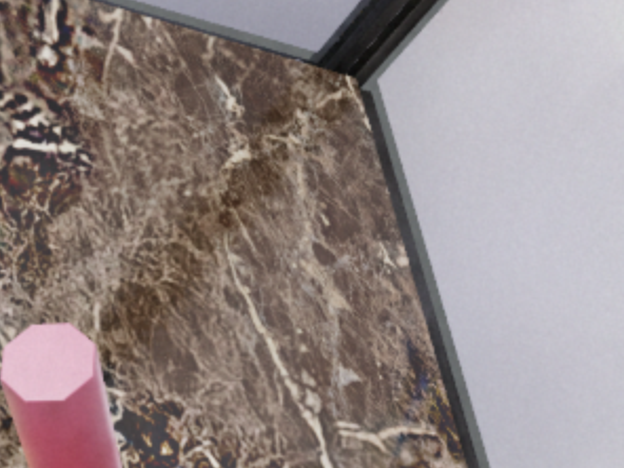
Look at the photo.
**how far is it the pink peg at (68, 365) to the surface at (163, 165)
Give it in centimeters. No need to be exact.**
59

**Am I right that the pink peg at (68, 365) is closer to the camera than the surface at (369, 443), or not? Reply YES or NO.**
YES

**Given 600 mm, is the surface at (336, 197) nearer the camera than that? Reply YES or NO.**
NO

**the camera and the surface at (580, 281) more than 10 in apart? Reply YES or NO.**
YES

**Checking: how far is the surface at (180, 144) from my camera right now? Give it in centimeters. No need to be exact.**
76

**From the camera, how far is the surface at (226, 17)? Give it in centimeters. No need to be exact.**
89

